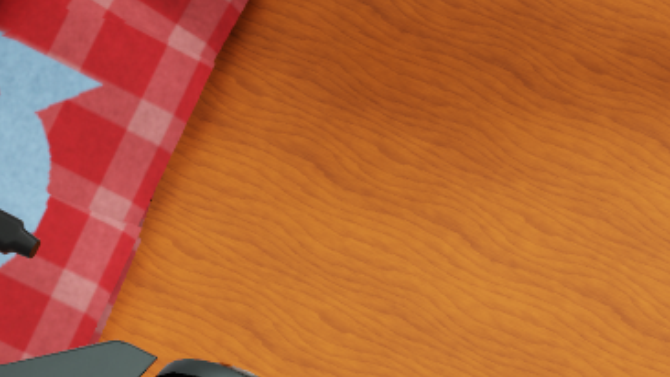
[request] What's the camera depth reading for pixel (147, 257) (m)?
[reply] Roughly 1.24 m.
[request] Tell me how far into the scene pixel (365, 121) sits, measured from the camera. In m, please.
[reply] About 1.28 m.
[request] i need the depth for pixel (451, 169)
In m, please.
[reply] It's 1.27 m away.
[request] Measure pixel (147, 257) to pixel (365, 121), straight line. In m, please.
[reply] That's roughly 0.11 m.
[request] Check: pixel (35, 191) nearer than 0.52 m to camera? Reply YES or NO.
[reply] NO
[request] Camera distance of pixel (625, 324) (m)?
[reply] The depth is 1.24 m.
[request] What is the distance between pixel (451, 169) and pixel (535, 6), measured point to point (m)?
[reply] Somewhere around 0.09 m.
